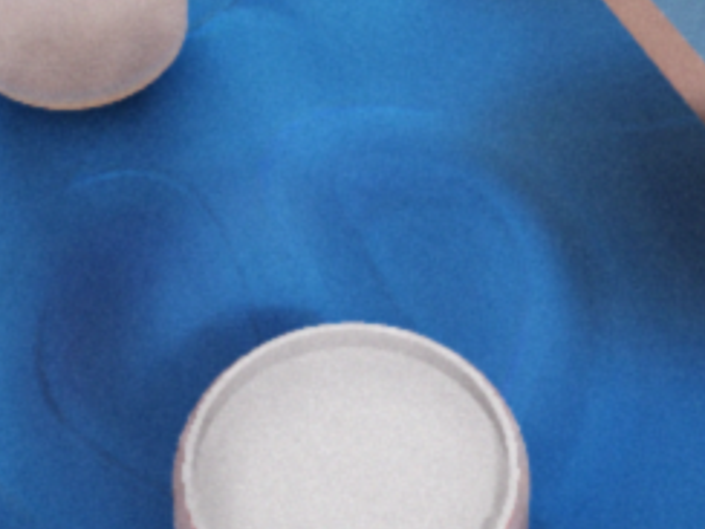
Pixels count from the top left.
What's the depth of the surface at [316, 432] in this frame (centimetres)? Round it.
Roughly 20cm.

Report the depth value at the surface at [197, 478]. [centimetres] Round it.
About 19cm.

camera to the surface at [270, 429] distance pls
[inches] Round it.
It's about 8in away.

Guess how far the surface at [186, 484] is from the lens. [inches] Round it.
7in from the camera.

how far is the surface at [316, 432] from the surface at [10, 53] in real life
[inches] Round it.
Somewhere around 6in.

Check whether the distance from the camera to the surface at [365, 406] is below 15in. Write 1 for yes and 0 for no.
1

